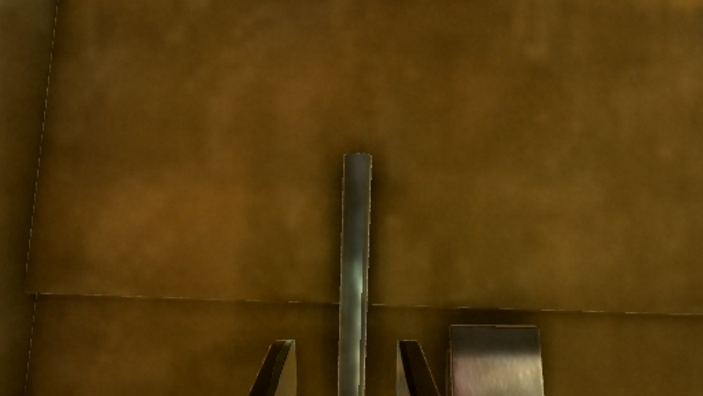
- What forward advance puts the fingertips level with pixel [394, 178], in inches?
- 1.0 in
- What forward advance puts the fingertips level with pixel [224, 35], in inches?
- 1.3 in
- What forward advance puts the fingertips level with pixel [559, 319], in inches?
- 0.7 in
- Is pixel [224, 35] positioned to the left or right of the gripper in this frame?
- left
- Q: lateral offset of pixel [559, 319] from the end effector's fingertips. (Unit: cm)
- 8.6 cm right
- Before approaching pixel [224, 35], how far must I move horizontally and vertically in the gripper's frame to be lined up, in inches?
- 1.9 in left, then 4.5 in up
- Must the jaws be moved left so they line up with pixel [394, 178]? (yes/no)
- no
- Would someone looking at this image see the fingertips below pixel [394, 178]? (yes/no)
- yes
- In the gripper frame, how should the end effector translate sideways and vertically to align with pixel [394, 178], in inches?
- 0.7 in right, then 2.3 in up
